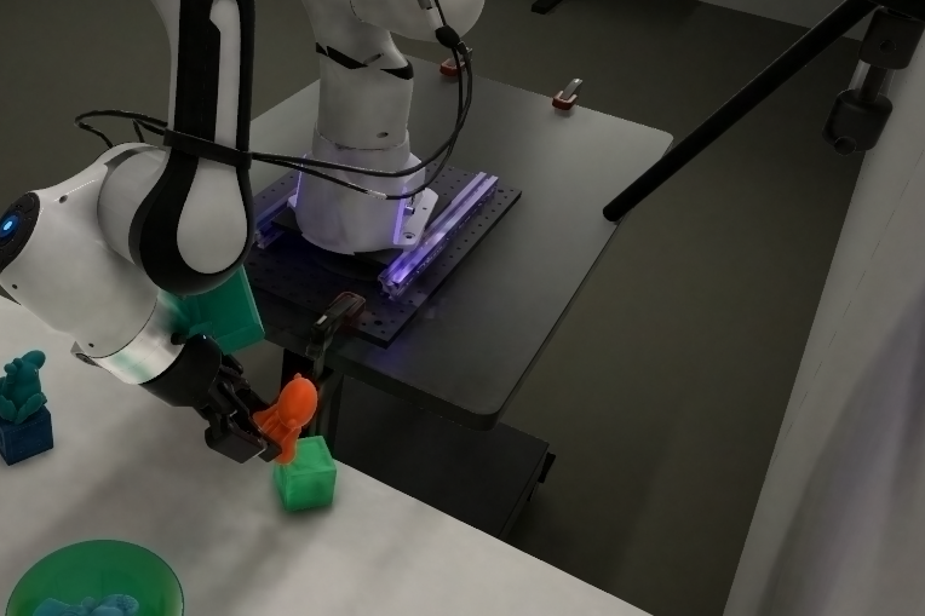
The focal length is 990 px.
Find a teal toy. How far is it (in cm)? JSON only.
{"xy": [23, 372], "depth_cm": 106.3}
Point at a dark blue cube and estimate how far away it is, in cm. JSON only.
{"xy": [33, 433], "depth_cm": 109.3}
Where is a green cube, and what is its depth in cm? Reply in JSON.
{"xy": [293, 485], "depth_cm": 105.6}
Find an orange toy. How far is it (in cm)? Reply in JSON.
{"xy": [289, 419], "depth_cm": 95.6}
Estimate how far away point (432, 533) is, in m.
1.072
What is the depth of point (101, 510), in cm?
105.6
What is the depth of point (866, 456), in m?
1.074
